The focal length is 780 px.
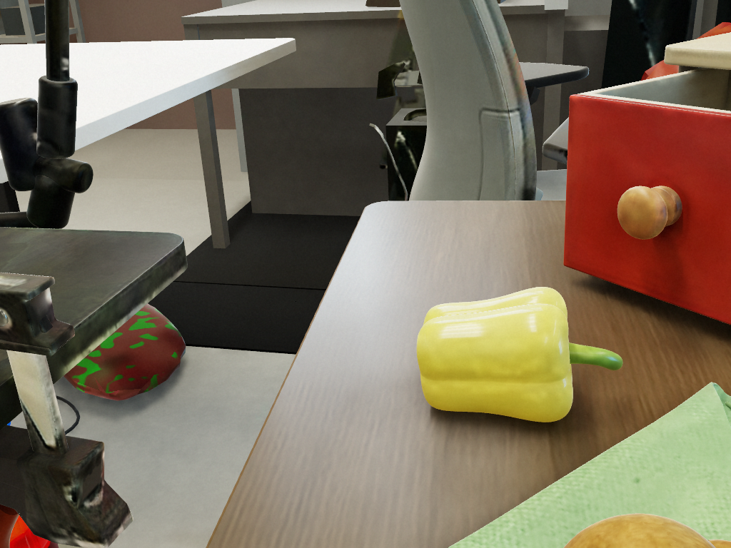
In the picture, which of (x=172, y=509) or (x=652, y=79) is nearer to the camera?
(x=652, y=79)

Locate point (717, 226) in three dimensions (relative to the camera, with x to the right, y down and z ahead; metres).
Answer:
(0.147, -0.020, 0.325)

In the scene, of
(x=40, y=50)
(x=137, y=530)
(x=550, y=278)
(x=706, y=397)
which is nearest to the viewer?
(x=706, y=397)

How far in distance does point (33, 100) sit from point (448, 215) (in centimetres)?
32.5

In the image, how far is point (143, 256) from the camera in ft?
1.498

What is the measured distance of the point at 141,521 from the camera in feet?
4.225

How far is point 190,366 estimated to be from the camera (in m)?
1.758

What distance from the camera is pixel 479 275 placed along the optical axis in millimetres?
422

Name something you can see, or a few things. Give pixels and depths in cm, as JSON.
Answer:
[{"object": "yellow pepper", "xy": [524, 372], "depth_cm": 27.4}]

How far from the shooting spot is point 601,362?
0.286 meters

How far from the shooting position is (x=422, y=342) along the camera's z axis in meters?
0.286

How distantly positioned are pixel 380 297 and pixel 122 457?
1195mm

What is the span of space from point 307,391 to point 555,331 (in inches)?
4.19

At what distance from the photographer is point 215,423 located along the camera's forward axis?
1542 millimetres

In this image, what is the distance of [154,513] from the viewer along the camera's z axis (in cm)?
130.4

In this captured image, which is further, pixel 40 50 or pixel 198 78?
pixel 40 50

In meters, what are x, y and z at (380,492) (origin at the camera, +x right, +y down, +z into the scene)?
(0.005, 0.073, 0.258)

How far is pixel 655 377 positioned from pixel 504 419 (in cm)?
7.1
